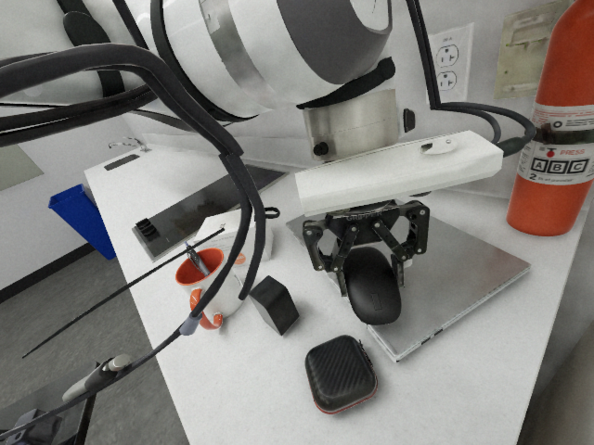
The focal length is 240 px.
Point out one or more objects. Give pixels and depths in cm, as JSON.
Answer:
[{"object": "black computer mouse", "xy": [376, 289], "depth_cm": 29.0}, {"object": "small black case", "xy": [353, 384], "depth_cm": 25.9}]

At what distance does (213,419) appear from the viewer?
29.9 cm

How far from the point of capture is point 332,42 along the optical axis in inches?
4.68

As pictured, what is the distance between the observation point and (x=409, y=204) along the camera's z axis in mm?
276

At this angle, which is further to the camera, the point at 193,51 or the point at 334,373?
the point at 334,373

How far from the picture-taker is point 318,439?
256mm

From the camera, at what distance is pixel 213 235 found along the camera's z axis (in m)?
0.12

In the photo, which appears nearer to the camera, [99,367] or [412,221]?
[99,367]

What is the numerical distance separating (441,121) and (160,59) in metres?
0.55

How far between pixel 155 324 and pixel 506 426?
1.679 ft

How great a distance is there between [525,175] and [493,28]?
0.746ft

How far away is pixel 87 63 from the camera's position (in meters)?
0.06

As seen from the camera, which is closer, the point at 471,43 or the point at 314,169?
the point at 314,169

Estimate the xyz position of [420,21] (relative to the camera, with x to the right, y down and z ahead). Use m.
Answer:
(0.093, -0.151, 0.183)

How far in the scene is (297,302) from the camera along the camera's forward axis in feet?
1.32

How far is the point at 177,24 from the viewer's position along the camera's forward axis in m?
0.14

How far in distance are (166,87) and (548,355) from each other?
0.94 m

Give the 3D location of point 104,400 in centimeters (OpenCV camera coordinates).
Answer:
(-104.2, 96.1, 131.7)
